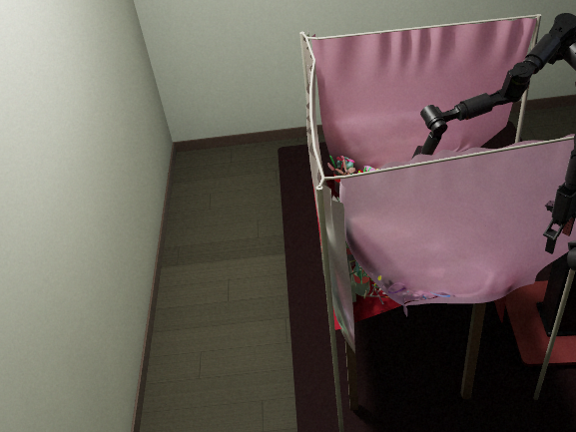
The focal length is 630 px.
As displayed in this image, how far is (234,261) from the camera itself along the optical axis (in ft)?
11.317

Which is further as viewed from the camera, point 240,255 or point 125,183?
point 240,255

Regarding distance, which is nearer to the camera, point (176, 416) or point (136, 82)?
point (176, 416)

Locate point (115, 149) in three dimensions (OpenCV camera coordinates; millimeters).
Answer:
(-797, -308, 2899)

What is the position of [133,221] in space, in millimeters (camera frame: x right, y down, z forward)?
(-753, 29, 3060)

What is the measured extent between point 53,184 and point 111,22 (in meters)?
1.264

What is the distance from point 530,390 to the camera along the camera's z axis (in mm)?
2683

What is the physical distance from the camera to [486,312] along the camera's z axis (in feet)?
9.877

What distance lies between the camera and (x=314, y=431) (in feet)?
8.680

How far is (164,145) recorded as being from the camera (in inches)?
156.19

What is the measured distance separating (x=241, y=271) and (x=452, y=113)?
1.554 metres

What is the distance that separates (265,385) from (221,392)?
0.201m

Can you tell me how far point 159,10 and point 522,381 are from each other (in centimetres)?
274.8

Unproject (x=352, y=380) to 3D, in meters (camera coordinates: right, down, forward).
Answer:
(0.263, 0.668, 2.549)

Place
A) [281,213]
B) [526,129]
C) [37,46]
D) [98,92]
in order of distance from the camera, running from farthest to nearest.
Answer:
[526,129]
[281,213]
[98,92]
[37,46]

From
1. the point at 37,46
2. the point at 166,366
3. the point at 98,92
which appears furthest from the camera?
the point at 166,366

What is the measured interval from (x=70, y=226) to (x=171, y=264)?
4.166 feet

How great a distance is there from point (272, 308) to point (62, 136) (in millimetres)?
1391

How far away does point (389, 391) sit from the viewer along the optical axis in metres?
2.749

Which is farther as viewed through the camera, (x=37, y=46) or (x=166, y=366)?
(x=166, y=366)

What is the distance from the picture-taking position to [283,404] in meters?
2.763

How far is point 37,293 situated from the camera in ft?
6.277

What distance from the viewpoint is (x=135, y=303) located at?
2936 millimetres
